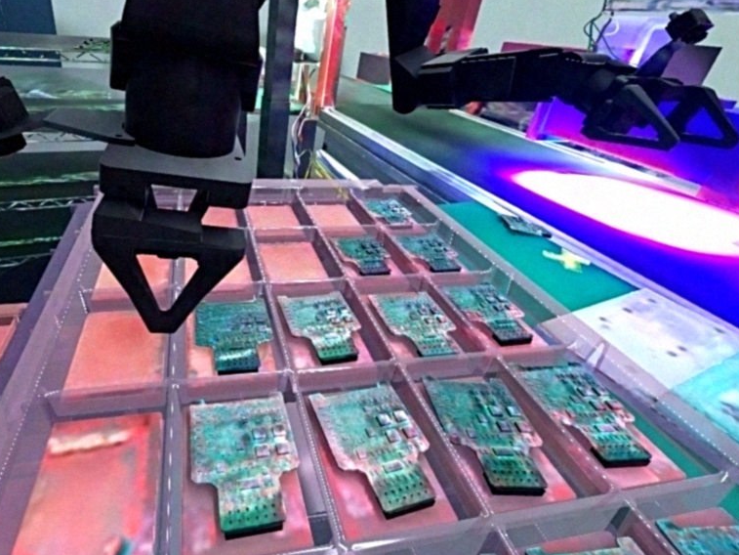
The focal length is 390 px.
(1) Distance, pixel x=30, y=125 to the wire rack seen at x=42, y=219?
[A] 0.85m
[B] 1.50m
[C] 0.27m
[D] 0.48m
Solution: [B] 1.50m
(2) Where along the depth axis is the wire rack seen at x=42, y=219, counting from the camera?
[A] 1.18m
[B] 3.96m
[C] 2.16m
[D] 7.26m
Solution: [A] 1.18m
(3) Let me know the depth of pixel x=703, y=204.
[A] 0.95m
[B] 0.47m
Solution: [A] 0.95m
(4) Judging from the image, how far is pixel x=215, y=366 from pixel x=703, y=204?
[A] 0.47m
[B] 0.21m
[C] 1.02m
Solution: [C] 1.02m
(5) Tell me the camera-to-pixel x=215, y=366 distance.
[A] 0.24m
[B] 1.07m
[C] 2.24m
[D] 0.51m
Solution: [A] 0.24m
